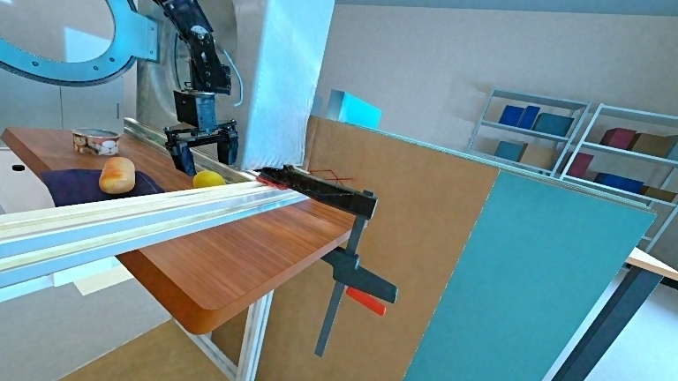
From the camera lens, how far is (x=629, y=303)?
844mm

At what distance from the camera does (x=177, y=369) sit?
67.5 cm

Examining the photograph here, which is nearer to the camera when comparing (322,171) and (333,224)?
(333,224)

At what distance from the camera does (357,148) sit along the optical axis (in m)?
0.513

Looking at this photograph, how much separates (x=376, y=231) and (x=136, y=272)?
39.8 centimetres

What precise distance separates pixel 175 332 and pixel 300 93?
0.845 meters

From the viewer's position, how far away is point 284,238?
0.321 metres

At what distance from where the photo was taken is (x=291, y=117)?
1.532 ft

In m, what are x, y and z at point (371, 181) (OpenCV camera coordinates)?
(0.068, -0.020, 0.507)

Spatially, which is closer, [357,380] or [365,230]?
[365,230]

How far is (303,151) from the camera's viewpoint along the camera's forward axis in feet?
1.770

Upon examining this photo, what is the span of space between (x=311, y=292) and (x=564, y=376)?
1137 mm

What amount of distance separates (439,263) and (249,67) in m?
0.478

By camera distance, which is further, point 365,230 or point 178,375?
point 178,375

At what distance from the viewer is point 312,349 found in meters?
0.655

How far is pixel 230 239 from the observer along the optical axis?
288 mm

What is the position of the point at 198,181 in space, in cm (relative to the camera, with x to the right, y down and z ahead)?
(-21.0, -1.4, 35.8)
